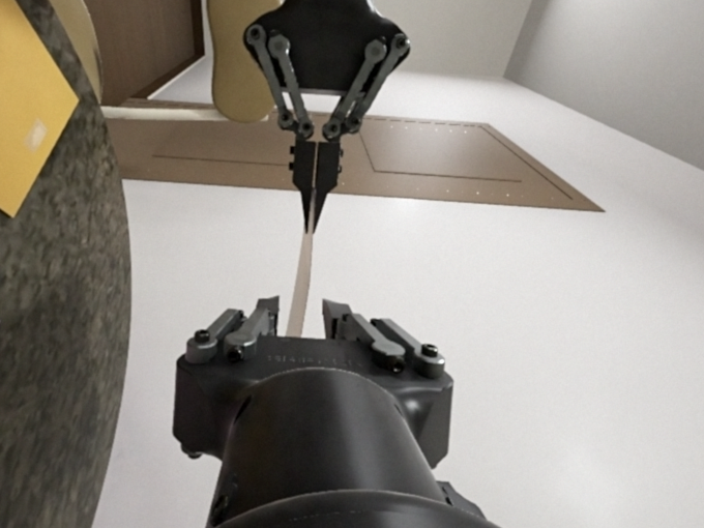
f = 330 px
1. What's the camera depth reading for point (426, 174)? Measure in millimetres.
about 1383 millimetres
2. What's the camera depth reading for point (231, 474)? Measure in millimetres.
about 65 millimetres
3. What's the camera depth reading for point (65, 268)? Measure in millimetres.
about 270 millimetres
4. What's the camera depth reading for point (437, 460)? Measure in millimetres.
about 122 millimetres
